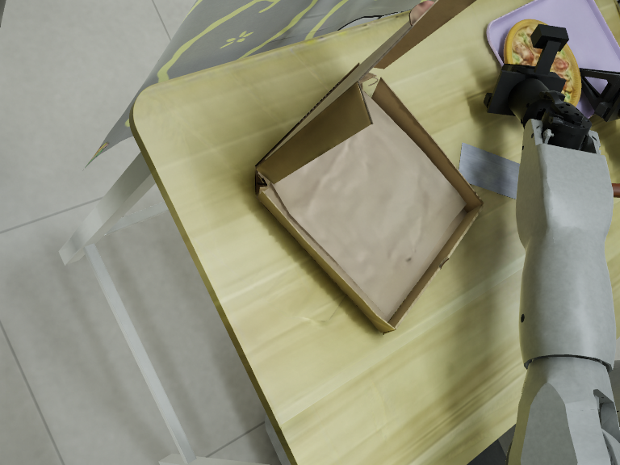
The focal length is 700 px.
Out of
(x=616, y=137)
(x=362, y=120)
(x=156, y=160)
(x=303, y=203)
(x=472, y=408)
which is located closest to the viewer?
(x=362, y=120)

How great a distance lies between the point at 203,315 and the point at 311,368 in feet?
2.528

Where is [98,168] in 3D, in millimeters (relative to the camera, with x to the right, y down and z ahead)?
(-463, -140, 1524)

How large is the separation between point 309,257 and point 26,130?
0.884 metres

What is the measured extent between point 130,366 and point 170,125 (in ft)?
2.588

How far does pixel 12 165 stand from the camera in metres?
1.438

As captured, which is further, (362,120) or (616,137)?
(616,137)

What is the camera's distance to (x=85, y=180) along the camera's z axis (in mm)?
1504

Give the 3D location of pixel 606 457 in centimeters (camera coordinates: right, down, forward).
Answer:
(29.4, 22.2, 69.0)

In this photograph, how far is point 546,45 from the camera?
0.964m

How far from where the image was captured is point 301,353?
2.715 ft

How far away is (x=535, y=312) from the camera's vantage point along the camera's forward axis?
0.788 m

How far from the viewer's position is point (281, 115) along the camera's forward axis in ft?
2.930

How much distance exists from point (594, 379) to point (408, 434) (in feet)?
0.798

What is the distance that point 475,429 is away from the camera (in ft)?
3.035

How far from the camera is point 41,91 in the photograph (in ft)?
4.933

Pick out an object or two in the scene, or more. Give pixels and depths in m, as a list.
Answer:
- brown cardboard pizza box (341, 113): 0.656 m

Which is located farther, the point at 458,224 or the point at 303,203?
the point at 458,224
